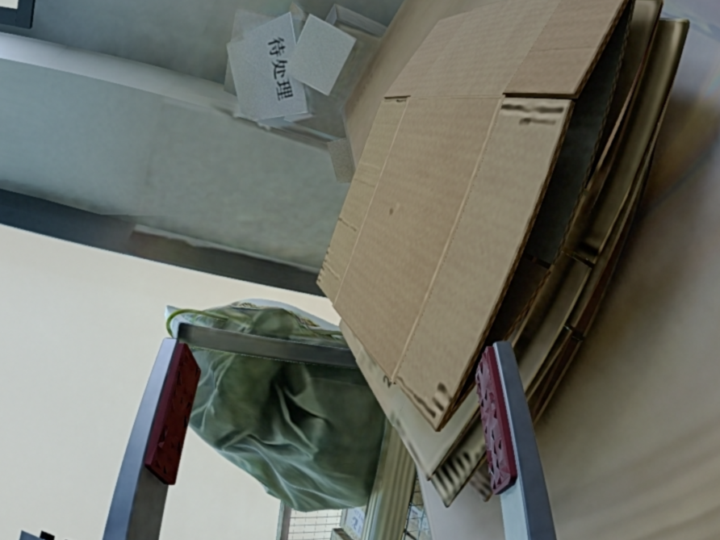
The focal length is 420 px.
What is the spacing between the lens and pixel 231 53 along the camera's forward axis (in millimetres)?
705

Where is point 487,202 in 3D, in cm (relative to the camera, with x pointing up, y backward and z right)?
(3.1, -18.8, 5.9)

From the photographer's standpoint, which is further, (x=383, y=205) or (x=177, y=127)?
(x=177, y=127)

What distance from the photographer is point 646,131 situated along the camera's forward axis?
0.552 feet

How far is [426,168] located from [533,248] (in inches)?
3.30

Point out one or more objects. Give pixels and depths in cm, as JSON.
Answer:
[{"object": "flattened brown cardboard box", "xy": [433, 200], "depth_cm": 22.7}]

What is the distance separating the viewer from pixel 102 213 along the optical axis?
850 mm

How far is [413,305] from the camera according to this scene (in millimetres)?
223

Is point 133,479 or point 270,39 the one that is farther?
point 270,39

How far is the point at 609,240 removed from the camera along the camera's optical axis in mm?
192

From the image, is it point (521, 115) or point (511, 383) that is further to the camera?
point (521, 115)

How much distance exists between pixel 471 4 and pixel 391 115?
24.6cm

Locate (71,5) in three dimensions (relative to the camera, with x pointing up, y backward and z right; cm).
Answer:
(51.4, -57.6, -57.4)

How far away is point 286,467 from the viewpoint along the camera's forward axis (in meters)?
0.621

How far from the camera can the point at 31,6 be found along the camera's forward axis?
540mm

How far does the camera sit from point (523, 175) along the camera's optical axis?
170 millimetres

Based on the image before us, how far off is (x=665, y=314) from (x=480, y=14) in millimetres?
233

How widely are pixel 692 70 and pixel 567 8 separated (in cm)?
8.9
